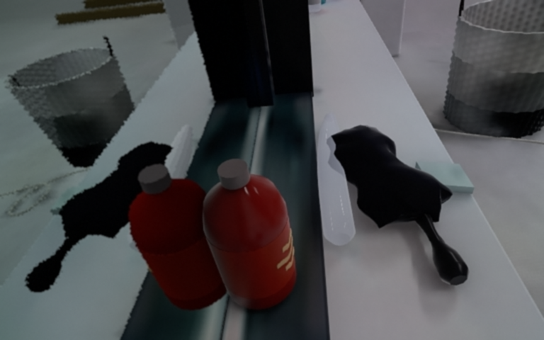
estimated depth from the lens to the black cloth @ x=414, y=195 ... 49.4 centimetres
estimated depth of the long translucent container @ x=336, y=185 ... 55.6 centimetres
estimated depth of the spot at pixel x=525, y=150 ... 127.5 centimetres
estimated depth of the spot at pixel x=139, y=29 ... 26.5 centimetres
